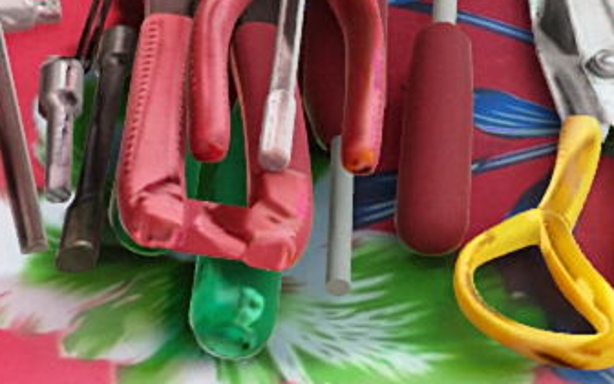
The surface at (147, 121) appears at a camera distance of 0.549 m.
Straight-line distance, the yellow handled scissors at (589, 22) to the dark metal rod at (90, 185): 0.165 m.
From the viewpoint, the yellow handled scissors at (589, 22) is farther than the surface at (306, 198) by approximately 0.105 m.
Between the red handled cutters at (364, 63) and the surface at (580, 101), the distance is 0.082 m.
In this image, the depth of the dark metal rod at (90, 185) is roughly 0.588 m.
As the crow flies, the surface at (441, 213) to the surface at (382, 66) is 0.043 m.
The surface at (580, 101) lies at roughly 0.619 m from the camera.
